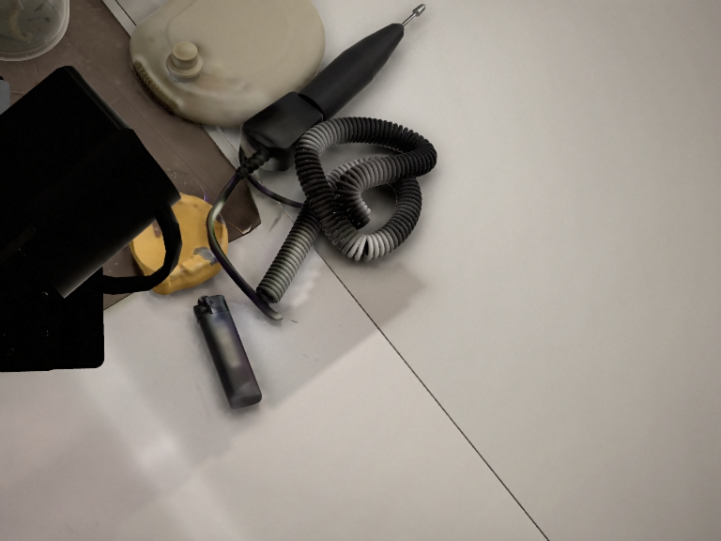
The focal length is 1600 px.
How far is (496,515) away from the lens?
0.892m

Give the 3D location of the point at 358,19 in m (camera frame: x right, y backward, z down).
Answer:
(-0.002, -1.087, -0.171)

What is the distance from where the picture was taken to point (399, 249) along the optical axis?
98.5 centimetres

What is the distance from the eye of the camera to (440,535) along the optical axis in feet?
2.894

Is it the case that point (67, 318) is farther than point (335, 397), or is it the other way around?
point (335, 397)

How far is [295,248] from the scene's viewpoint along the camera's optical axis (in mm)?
959

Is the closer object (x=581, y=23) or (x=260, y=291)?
(x=260, y=291)

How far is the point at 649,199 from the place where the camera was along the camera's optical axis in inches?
40.35

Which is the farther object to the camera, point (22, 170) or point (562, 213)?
point (562, 213)

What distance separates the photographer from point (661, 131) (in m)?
1.057

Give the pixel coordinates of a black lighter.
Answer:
(207, 311)

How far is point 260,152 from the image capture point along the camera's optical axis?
0.986 meters

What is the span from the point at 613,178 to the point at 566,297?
100 mm

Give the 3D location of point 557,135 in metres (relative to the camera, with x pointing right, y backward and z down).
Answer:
(0.129, -1.047, -0.088)

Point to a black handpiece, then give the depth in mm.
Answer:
(290, 131), 993 mm

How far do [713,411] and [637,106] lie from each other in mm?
231

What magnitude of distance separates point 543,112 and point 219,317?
0.895ft

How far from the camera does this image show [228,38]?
1031mm

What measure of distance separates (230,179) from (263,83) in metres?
0.082
